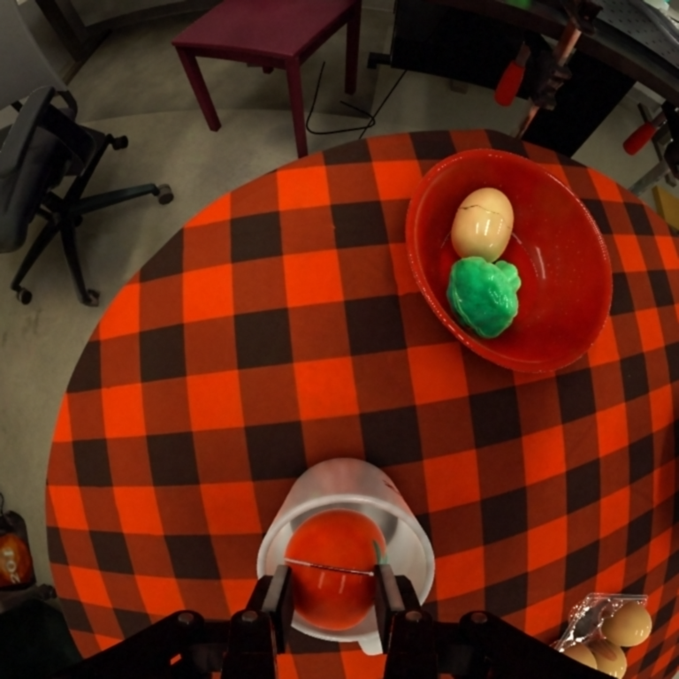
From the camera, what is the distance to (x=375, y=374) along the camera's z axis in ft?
0.802

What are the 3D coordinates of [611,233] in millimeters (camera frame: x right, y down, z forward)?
(277, -107, 270)

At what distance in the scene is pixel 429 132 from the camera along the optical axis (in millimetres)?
282

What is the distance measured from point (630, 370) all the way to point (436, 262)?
21.6 centimetres

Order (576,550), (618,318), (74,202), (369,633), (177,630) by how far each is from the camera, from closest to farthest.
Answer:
(177,630) → (369,633) → (576,550) → (618,318) → (74,202)

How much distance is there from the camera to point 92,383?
0.239m

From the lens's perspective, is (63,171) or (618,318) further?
(63,171)

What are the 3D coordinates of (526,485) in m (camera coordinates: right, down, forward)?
(0.146, 0.114, 0.230)

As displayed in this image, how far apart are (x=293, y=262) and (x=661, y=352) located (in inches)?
14.54

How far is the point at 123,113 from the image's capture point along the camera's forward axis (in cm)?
116.2

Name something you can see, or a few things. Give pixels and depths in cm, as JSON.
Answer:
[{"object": "beige oval food", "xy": [492, 197], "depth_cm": 22.2}, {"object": "broccoli", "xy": [478, 303], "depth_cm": 21.1}, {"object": "red tomato", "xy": [354, 596], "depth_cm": 10.8}, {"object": "clear egg carton", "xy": [581, 626], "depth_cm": 19.4}]

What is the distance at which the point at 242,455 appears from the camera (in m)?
0.233

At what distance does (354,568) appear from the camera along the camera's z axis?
11.4 cm

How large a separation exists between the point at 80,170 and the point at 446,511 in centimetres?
123.6

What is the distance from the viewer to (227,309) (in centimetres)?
25.1

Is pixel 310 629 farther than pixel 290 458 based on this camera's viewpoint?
No

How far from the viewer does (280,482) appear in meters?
0.231

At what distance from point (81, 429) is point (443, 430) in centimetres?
29.1
